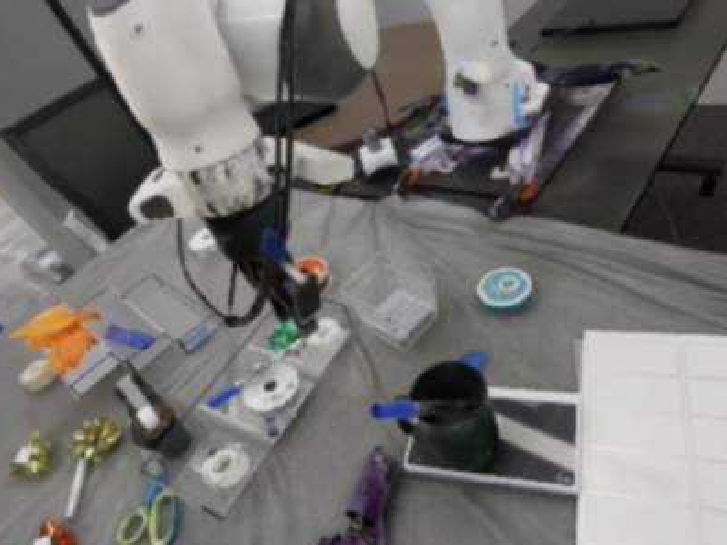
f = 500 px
The physical width of the clear container at [390, 279] comes out to four inches.
